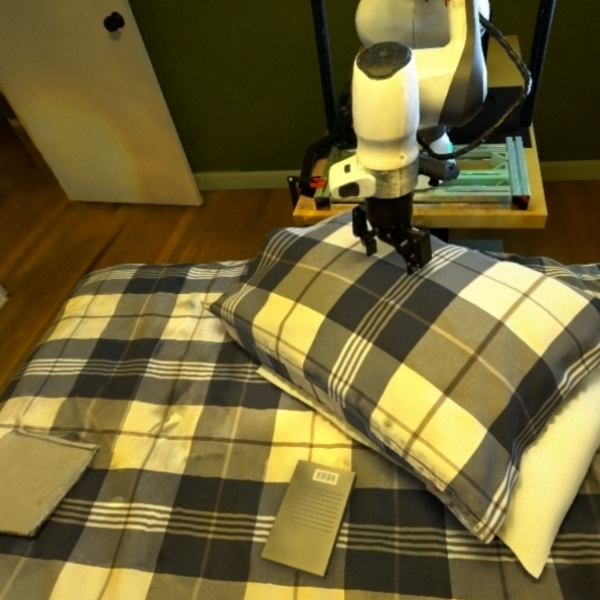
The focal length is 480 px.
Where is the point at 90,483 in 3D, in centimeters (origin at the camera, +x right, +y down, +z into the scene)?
(-38.3, 33.7, 87.5)

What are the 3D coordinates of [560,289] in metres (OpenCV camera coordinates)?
(0.425, -0.017, 0.756)

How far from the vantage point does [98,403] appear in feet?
3.27

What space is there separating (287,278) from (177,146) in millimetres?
1797

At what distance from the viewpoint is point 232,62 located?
2313 mm

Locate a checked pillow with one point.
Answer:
(360,331)

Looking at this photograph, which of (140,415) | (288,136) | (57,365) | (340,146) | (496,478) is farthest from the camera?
(288,136)

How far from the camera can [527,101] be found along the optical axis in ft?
4.26

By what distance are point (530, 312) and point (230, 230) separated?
1.97 m

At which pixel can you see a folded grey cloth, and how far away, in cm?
(32, 476), 87.0 cm

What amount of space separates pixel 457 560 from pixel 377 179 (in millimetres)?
574

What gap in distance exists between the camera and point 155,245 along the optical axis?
2529mm

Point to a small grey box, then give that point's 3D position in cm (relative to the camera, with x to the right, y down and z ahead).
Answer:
(306, 540), at (1.0, 37.6, 72.1)

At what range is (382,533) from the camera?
0.73 m

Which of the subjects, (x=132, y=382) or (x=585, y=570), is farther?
(x=132, y=382)

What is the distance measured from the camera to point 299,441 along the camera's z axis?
2.857 feet

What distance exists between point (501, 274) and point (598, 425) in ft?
0.94

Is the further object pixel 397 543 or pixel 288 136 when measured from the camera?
pixel 288 136

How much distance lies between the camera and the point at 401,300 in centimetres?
75.3

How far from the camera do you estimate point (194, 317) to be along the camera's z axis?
1146 mm
